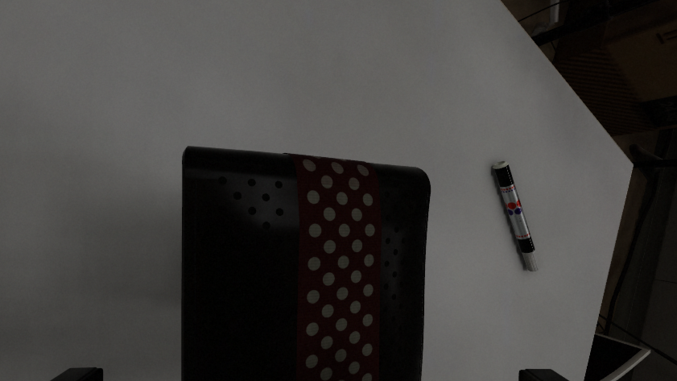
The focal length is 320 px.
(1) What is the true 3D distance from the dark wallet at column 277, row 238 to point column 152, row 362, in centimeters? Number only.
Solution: 18.5
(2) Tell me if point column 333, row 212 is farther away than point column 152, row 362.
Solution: no
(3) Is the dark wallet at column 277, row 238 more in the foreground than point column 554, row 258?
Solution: yes
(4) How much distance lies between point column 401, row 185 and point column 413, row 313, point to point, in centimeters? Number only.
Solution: 4.9
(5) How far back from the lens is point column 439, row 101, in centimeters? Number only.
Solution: 34.4
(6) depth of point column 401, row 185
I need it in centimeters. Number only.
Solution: 11.4
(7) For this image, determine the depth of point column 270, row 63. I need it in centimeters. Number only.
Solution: 24.9
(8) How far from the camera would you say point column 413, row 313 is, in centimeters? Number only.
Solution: 12.0
